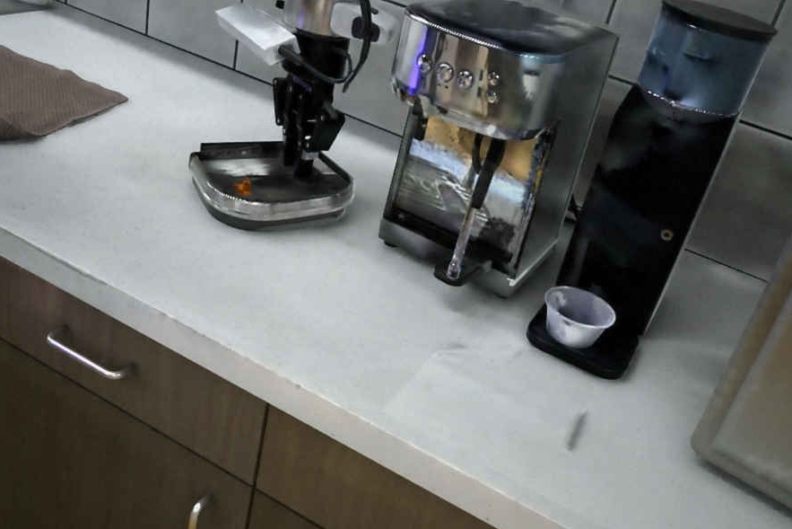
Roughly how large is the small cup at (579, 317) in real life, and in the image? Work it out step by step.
Actual size ≈ 7.1 cm
Edge pixels: (547, 317), (615, 317)
Apparent size = 615 - 547 = 68 px
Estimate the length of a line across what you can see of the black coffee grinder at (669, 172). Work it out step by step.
Actual size ≈ 11.8 cm
Edge pixels: (603, 144), (709, 190)
Apparent size = √((709 - 603)² + (190 - 144)²) = 116 px
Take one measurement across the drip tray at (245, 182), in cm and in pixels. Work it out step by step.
Actual size ≈ 19.2 cm
Edge pixels: (194, 186), (354, 186)
Apparent size = 354 - 194 = 160 px
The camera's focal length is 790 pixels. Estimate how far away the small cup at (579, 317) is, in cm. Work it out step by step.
Depth = focal length × actual size / apparent size = 790 × 7.1 / 68 = 82.5 cm
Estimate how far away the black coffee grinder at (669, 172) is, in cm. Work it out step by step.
Depth = focal length × actual size / apparent size = 790 × 11.8 / 116 = 80.4 cm
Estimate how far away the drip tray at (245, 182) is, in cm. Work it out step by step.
Depth = focal length × actual size / apparent size = 790 × 19.2 / 160 = 94.8 cm
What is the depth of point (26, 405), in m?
0.98
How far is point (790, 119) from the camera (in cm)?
103.4
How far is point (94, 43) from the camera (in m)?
1.38
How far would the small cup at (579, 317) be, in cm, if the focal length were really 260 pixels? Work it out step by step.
Depth = focal length × actual size / apparent size = 260 × 7.1 / 68 = 27.1 cm
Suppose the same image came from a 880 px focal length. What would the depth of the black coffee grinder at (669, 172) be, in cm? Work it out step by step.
Depth = focal length × actual size / apparent size = 880 × 11.8 / 116 = 89.5 cm
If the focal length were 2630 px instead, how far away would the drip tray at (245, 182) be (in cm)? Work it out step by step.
Depth = focal length × actual size / apparent size = 2630 × 19.2 / 160 = 315.6 cm
